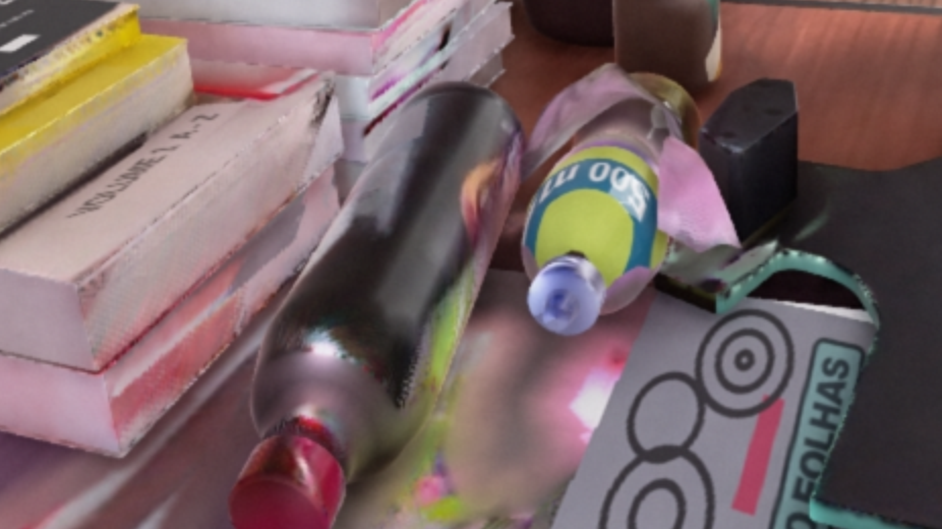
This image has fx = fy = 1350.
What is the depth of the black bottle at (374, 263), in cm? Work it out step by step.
Actual size: about 6.9 cm
Edge pixels: (323, 237), (469, 312)
Size in pixels = sqrt((469 - 323)^2 + (312 - 237)^2) = 164 px
Distance from the camera = focal length * actual size / size in pixels = 1350 * 6.9 / 164 = 56.8 cm
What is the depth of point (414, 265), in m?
0.540
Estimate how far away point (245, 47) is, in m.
0.748
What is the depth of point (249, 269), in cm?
64.1
